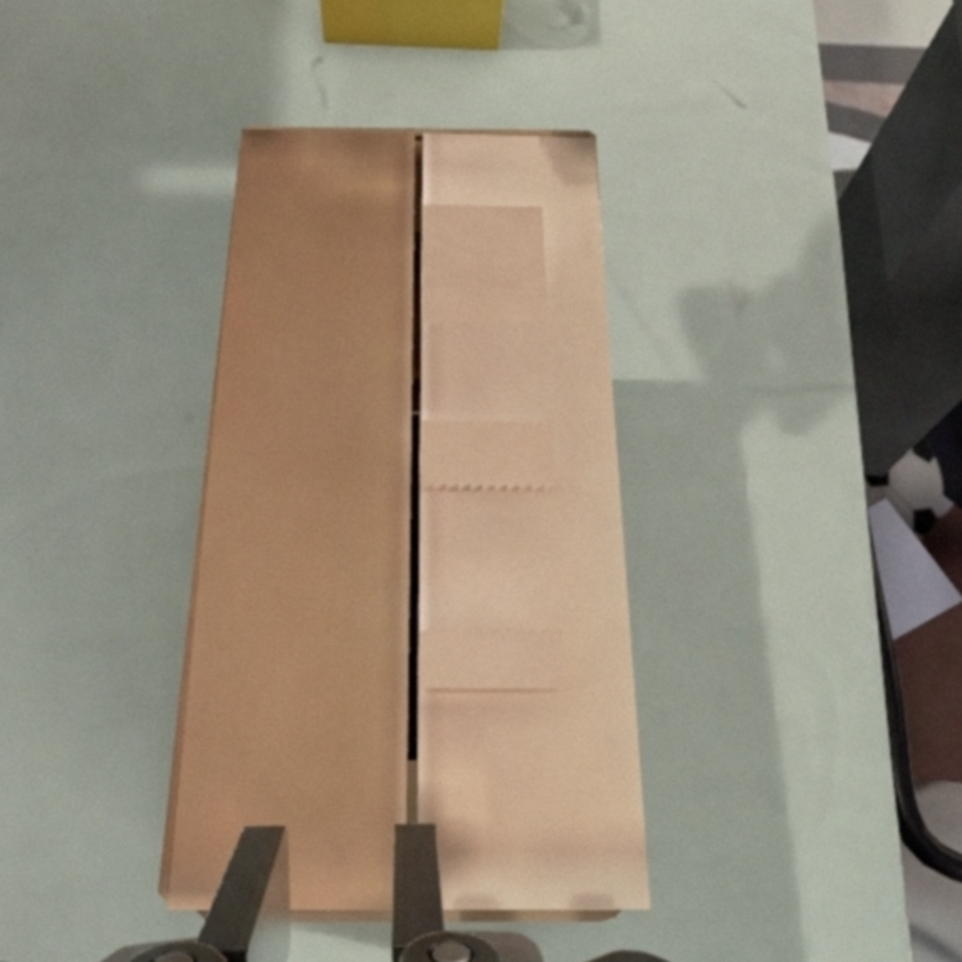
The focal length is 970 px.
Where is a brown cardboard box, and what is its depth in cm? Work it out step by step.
Location: (333, 331)
Edge pixels: (198, 523), (622, 523)
Size in pixels = 622 - 198 = 424 px
True size ≈ 10.5 cm
Distance = focal length * true size / size in pixels = 970 * 10.5 / 424 = 24.0 cm
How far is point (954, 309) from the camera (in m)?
0.720
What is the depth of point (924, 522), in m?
0.956
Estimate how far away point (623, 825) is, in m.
0.216
